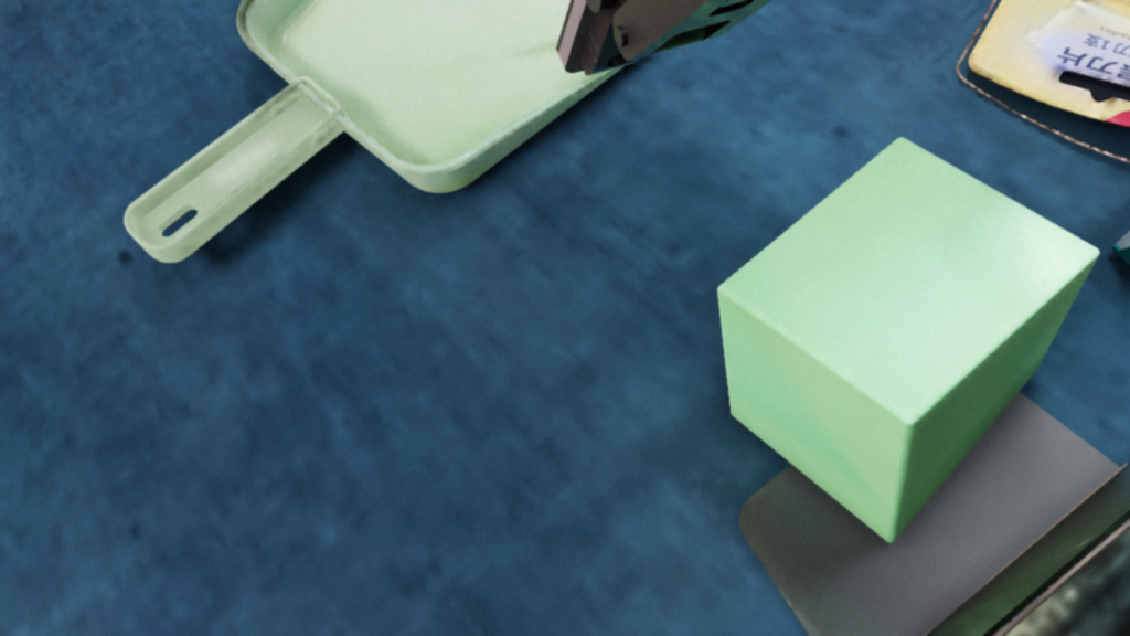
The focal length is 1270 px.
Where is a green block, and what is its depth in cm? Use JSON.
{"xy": [894, 261], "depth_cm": 31.7}
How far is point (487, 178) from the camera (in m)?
0.429
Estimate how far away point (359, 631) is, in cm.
37.0
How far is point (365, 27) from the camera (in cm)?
46.1
